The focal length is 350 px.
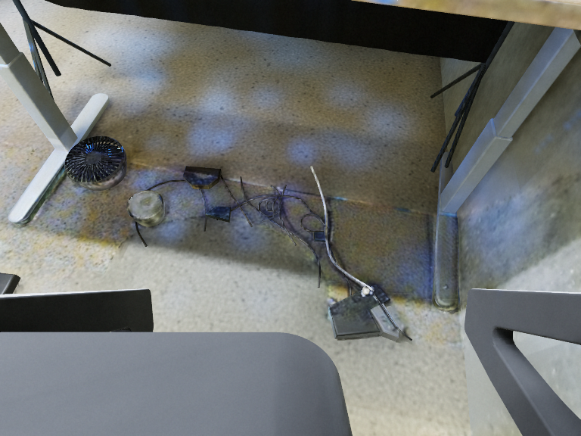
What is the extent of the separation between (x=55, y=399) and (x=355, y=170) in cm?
137.7

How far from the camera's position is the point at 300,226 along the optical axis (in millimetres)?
1210

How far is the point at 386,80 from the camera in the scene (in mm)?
1681

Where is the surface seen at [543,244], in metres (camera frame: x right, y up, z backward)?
(0.545, -0.056, -0.749)

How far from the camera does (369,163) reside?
1382 mm

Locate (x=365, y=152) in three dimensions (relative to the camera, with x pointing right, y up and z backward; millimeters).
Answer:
(303, 266, -1415)

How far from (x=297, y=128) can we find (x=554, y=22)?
1158 mm

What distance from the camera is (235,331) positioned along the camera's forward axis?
3.307ft

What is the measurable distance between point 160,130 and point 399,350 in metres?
1.21

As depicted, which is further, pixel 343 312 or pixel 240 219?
pixel 240 219

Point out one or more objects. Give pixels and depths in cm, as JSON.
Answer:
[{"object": "short tapered cylinder", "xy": [141, 210], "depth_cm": 114.1}, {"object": "floor fan", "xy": [91, 162], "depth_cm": 122.4}]

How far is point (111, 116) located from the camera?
1.47 meters

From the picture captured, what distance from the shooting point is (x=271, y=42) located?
5.986ft

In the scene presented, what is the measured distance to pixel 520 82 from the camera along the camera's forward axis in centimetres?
85.9

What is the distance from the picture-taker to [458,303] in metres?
1.05

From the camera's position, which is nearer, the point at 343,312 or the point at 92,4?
the point at 343,312

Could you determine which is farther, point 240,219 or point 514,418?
point 240,219

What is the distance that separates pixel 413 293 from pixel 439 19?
848 millimetres
